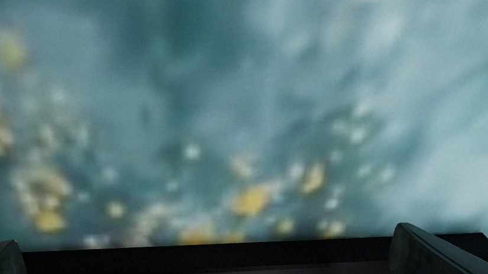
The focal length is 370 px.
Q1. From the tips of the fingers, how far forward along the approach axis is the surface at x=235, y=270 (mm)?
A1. 26 millimetres in the pointing direction.

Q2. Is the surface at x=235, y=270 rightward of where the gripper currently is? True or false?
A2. True.

